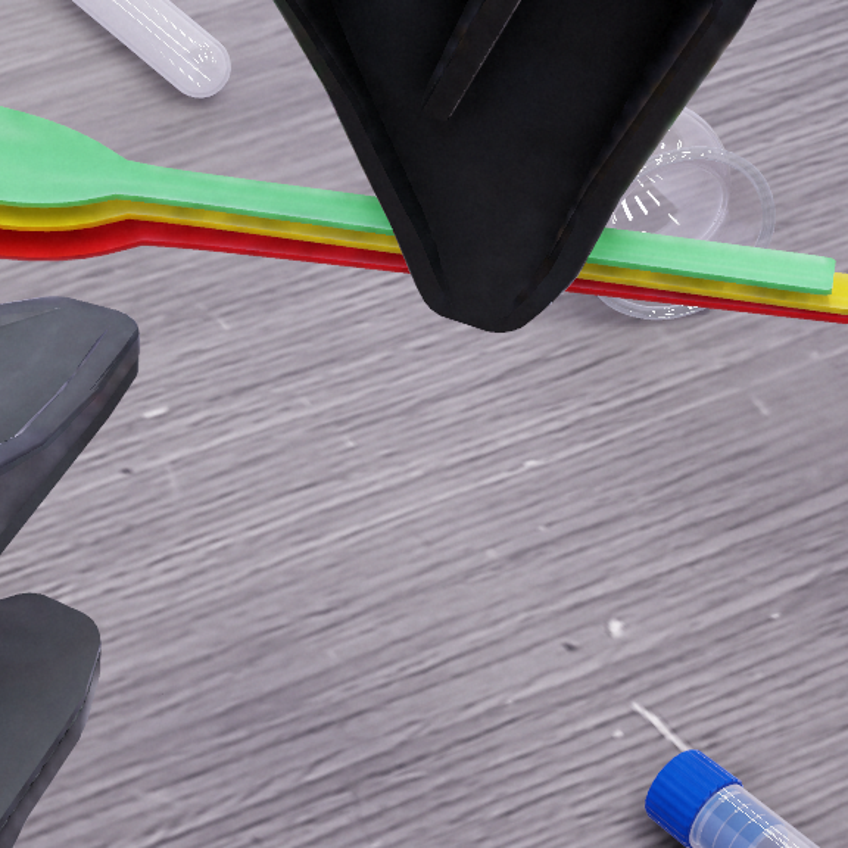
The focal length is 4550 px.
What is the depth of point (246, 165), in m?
0.833
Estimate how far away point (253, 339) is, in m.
0.796
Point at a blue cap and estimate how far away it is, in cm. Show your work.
Location: (694, 772)
Endpoints: (661, 827), (715, 762)
Span in the image = √((715 - 661)² + (827 - 762)²) = 85 px
Physical span ≈ 1.3 cm
Depth = focal length · physical span / span in the image = 4550 · 1.3 / 85 = 69.6 cm
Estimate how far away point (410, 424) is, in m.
0.779
